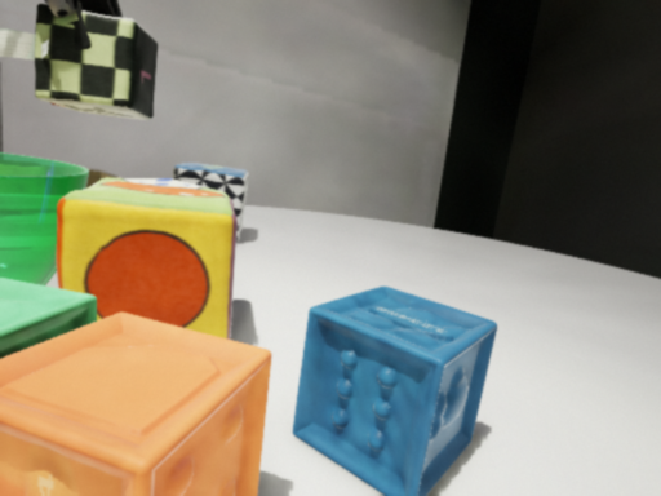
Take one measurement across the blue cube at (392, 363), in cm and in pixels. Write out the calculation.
Real span ≈ 7.7 cm
Endpoints: (365, 482), (409, 293)
Span in pixels = √((409 - 365)² + (482 - 293)²) = 194 px
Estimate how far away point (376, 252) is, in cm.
54.7
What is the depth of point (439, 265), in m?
0.52
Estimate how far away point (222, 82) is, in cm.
92.4
